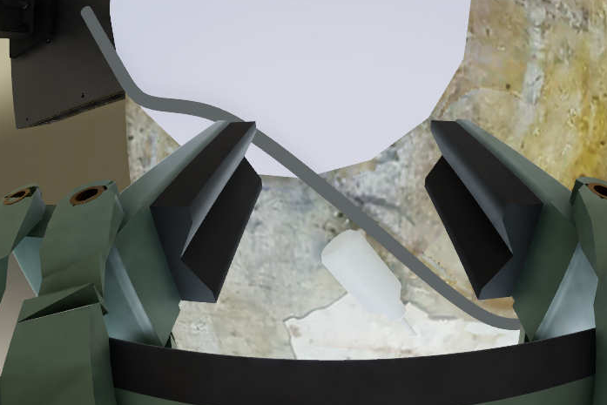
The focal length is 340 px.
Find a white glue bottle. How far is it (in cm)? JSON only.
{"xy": [348, 259], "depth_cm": 17.5}
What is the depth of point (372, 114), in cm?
17.5
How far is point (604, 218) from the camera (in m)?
0.034
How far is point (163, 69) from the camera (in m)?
0.174
